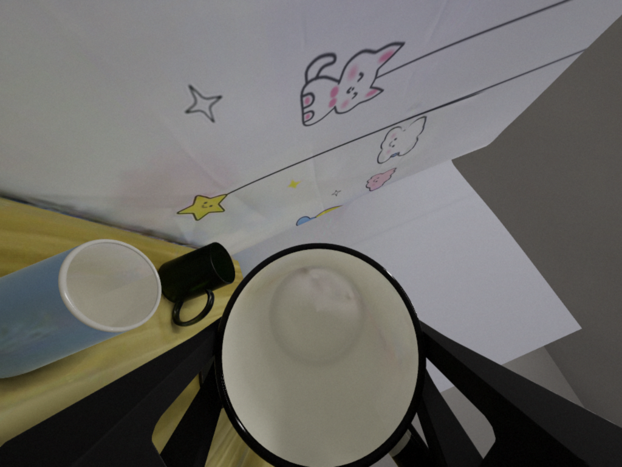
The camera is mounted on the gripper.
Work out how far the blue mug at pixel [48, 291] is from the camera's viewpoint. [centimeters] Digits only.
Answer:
12.7
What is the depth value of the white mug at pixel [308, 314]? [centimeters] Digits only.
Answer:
16.1
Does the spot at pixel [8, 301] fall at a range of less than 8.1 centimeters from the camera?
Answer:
No.
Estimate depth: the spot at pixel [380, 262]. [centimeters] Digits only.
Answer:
67.4
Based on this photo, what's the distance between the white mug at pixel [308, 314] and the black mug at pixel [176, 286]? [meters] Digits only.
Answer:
0.265
